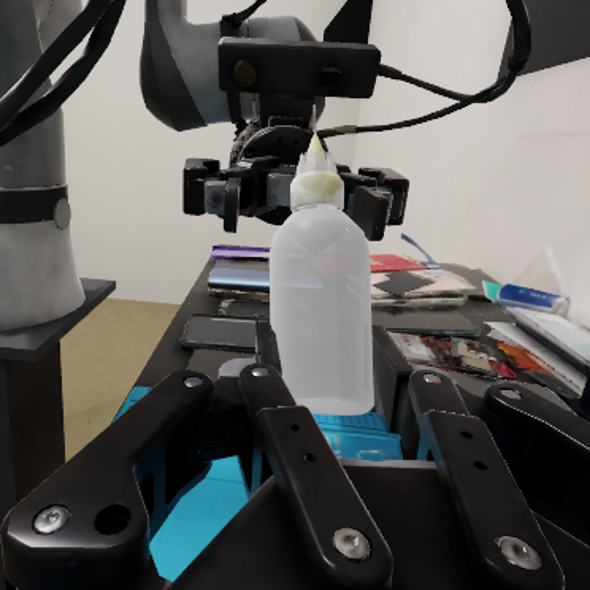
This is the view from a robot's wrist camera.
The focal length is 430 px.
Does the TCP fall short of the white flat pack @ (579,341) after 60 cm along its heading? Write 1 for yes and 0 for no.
0

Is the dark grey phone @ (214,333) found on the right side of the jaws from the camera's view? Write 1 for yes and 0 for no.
0

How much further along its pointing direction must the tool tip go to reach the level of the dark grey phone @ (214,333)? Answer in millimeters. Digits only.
282

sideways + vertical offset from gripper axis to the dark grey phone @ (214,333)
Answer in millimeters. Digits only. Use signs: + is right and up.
-62, -127

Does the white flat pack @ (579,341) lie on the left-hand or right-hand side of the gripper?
right

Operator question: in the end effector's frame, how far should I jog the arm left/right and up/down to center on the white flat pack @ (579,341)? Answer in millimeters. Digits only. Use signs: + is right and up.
329, -128

